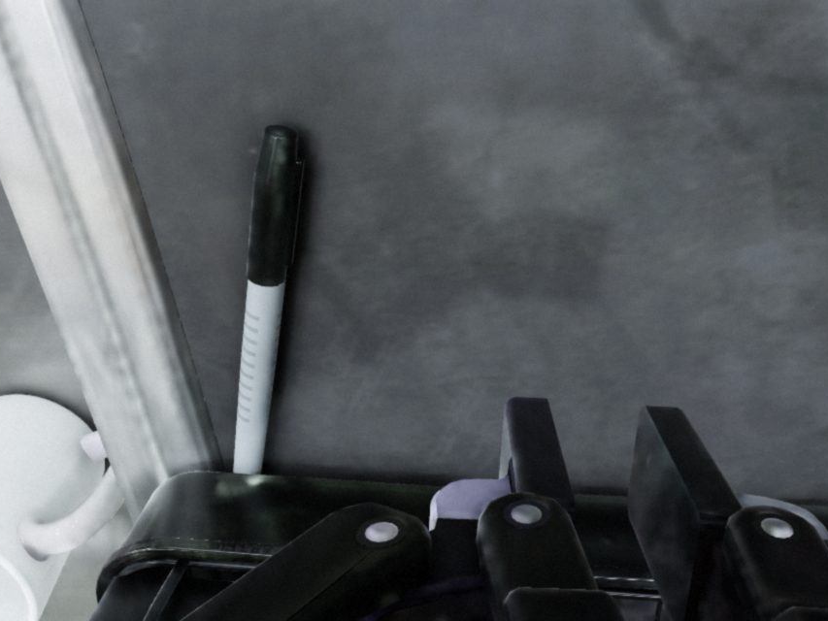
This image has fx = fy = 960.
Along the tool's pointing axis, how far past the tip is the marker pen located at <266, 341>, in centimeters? 13.8cm
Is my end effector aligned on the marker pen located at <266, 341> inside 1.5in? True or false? false
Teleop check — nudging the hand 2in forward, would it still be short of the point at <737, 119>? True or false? true
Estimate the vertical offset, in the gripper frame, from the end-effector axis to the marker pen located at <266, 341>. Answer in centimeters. down: 3.3cm
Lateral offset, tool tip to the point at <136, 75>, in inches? left: 4.4in
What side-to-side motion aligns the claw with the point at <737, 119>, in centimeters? right: 5.8cm
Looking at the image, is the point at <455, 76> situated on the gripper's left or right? left
